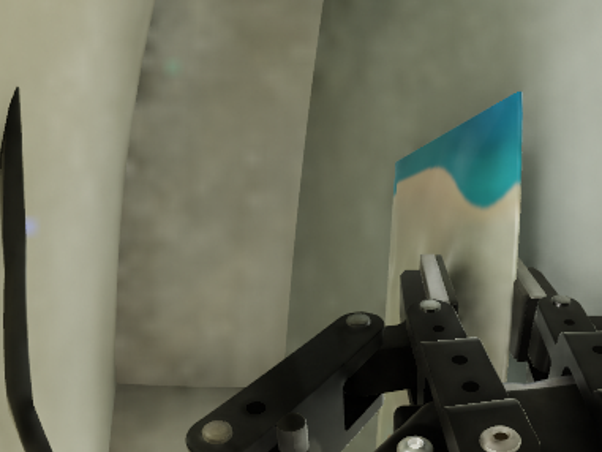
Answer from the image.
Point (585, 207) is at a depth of 138 millimeters.
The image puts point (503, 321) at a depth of 135 millimeters.
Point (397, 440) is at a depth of 78 millimeters.
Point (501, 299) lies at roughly 137 millimeters from the camera.
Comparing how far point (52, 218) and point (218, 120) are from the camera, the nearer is point (52, 218).
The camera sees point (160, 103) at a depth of 398 millimeters.
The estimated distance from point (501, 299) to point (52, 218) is 129 millimeters.
